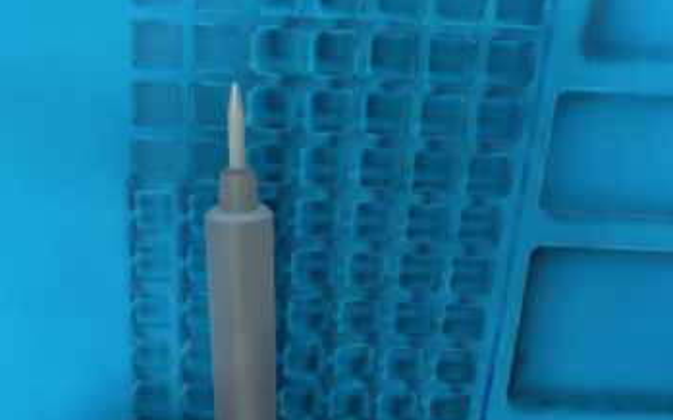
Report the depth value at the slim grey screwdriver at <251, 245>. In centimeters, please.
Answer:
7.9 centimeters
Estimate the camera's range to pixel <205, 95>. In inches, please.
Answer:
3.3 inches
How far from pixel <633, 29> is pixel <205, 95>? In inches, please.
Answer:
2.5 inches
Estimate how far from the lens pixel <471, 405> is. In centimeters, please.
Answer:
9.9 centimeters
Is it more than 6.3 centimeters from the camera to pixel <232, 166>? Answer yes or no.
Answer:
Yes
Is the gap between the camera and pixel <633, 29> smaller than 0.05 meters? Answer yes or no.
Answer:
No
